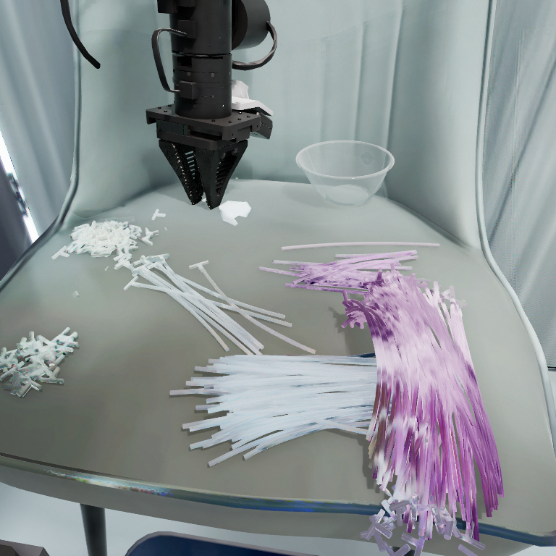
less depth (the surface at (253, 1) vs the surface at (252, 313)):
the surface at (252, 313)
3D distance between the surface at (238, 399) and the surface at (252, 313):
9 centimeters
the surface at (165, 83) or the surface at (426, 458) farther away:
the surface at (165, 83)
